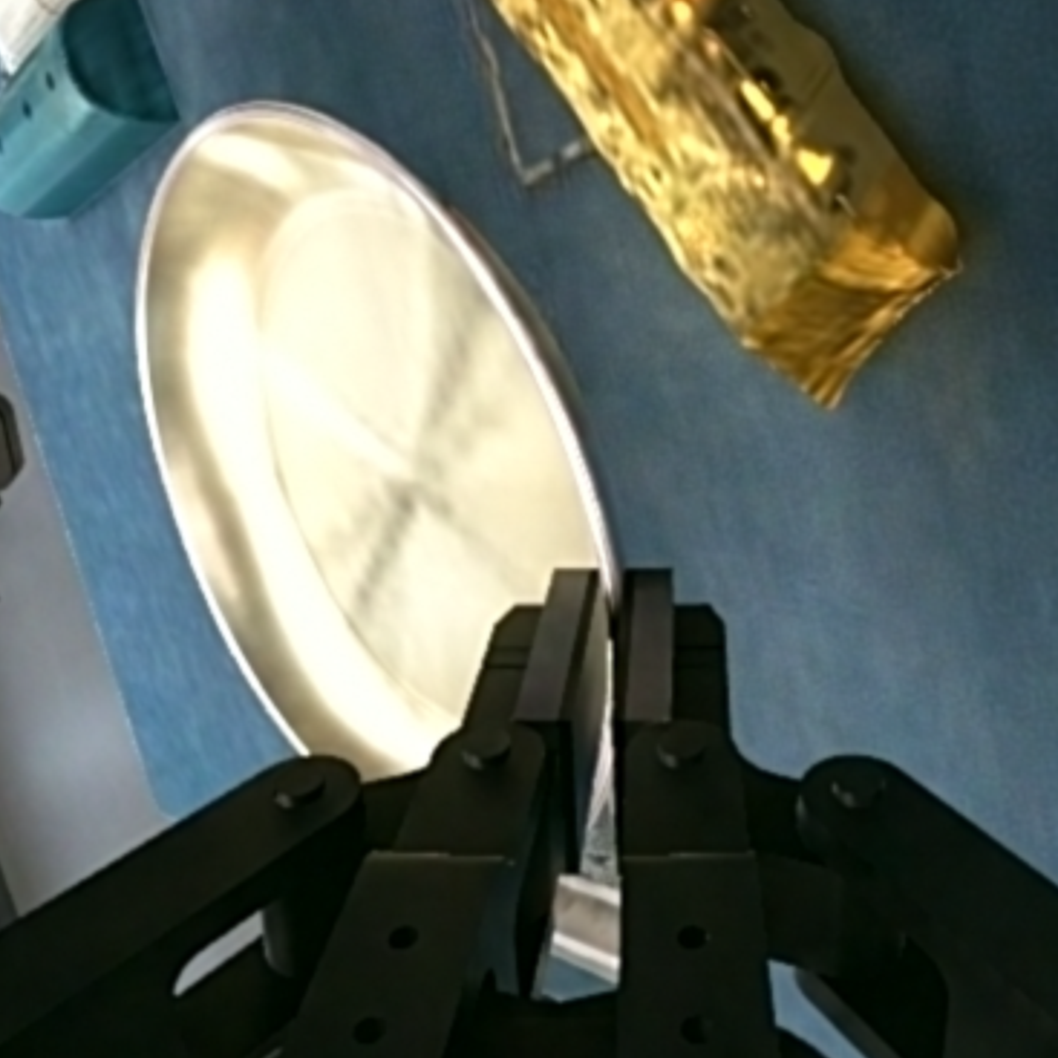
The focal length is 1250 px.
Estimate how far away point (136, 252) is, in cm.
63.9
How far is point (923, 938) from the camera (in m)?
0.113
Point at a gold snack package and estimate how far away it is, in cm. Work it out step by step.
Pixel: (701, 18)
Opposite edges: (596, 143), (786, 9)
Apparent size = sqrt((786 - 596)**2 + (143 - 9)**2) = 232 px
Actual size ~ 5.9 cm
Depth = focal length * actual size / apparent size = 1250 * 5.9 / 232 = 31.8 cm
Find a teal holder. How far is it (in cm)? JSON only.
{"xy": [64, 157], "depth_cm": 59.2}
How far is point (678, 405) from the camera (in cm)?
39.5
